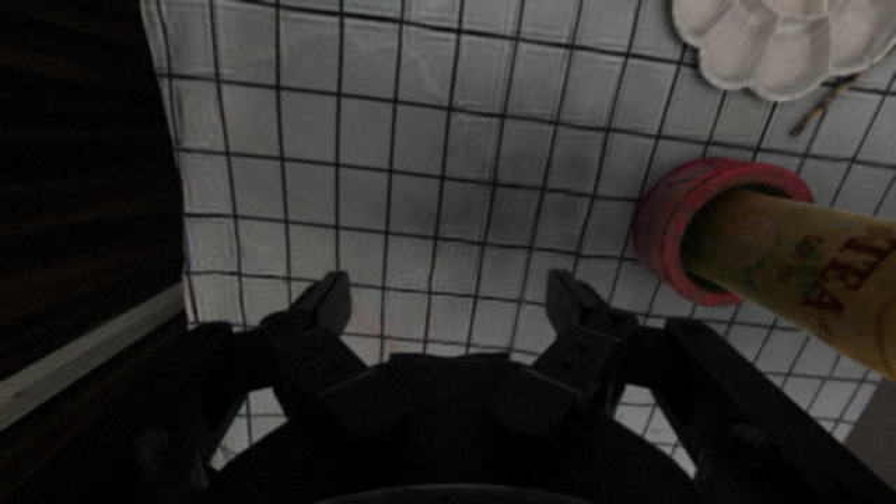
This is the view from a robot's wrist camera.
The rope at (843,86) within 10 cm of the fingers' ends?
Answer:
no
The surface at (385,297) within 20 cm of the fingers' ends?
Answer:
yes
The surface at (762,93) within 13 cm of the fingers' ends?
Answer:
no
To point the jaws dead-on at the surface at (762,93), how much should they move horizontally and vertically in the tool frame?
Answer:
right: 21.4 cm and up: 9.0 cm
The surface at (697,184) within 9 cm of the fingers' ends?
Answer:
no
